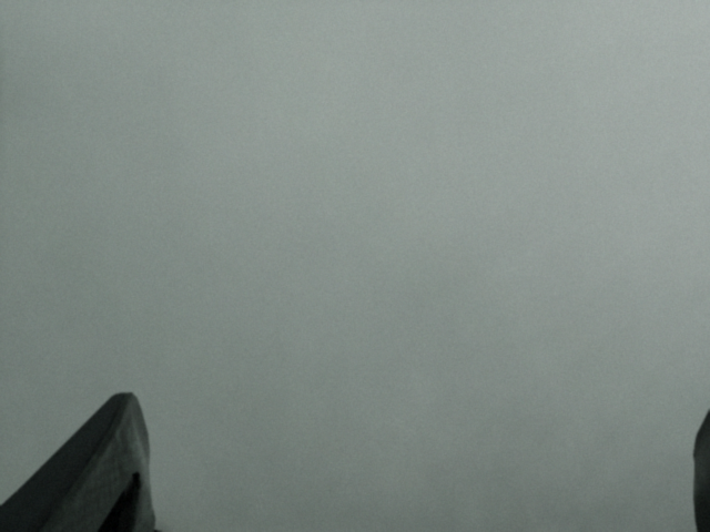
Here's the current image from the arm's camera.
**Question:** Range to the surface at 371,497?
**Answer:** 399mm.

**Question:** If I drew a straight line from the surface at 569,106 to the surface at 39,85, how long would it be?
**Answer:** 265mm.

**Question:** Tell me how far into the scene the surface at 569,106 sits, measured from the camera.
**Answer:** 364mm.

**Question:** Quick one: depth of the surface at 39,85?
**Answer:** 356mm.

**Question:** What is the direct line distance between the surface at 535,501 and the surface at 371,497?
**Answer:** 92mm.

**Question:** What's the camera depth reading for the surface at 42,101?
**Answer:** 357mm.

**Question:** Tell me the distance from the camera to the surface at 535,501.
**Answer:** 402mm.

